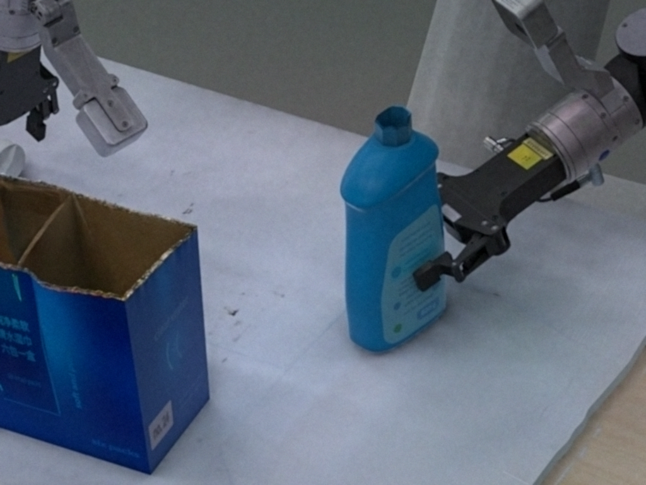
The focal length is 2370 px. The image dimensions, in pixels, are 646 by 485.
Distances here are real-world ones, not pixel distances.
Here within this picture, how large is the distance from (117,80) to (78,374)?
0.277 m

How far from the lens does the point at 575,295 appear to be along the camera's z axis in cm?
187.3

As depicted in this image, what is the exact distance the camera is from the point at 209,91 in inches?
84.00

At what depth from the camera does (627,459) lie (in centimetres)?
173.4

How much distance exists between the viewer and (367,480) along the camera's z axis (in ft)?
5.633

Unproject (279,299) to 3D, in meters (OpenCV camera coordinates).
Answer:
(-0.034, 0.045, 1.889)

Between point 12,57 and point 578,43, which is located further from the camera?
point 578,43

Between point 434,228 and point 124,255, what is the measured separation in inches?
9.36

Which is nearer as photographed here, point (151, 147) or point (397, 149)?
point (397, 149)

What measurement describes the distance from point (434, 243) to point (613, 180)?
0.850 meters

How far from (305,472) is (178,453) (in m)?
0.098

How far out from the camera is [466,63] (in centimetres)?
232.5

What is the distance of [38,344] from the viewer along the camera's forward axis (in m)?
1.703

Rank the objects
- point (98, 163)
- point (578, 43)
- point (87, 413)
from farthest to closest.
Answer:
point (578, 43), point (98, 163), point (87, 413)

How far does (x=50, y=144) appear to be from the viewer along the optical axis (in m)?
2.081

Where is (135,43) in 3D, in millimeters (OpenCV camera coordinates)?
(-272, -288, 3443)

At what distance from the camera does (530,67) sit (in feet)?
7.595
